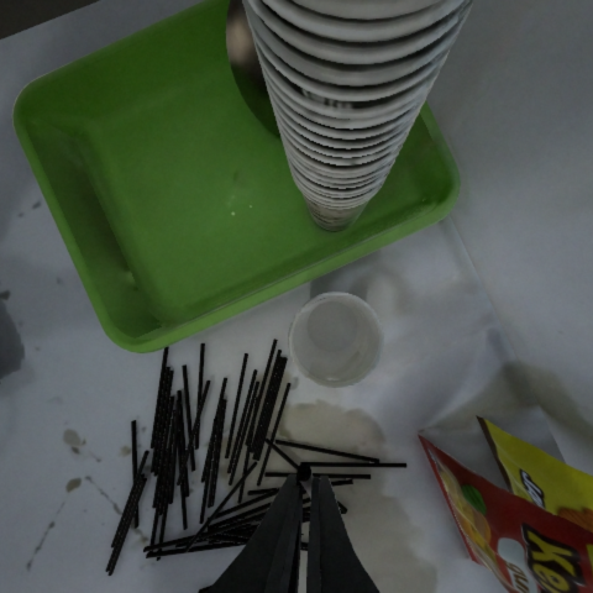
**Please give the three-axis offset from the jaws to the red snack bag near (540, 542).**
right by 15.0 centimetres, down by 10.0 centimetres, forward by 5.5 centimetres

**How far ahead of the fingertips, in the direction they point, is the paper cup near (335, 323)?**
16.8 centimetres

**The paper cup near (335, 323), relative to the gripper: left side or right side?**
right

